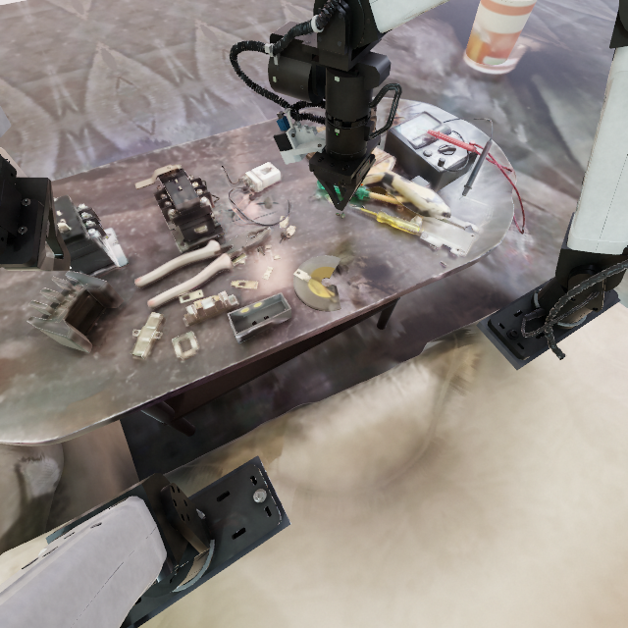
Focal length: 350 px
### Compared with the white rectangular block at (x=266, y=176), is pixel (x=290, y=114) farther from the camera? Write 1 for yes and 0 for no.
0

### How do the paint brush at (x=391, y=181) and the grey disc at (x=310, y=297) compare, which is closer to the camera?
The grey disc.

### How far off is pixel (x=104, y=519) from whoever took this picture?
~21.4 centimeters.

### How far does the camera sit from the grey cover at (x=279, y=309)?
~50.2 centimeters.

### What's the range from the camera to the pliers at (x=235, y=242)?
~55.0 centimeters.

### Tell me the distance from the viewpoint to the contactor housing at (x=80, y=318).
~47.4 centimeters.

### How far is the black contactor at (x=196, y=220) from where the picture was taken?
~52.6 centimeters.

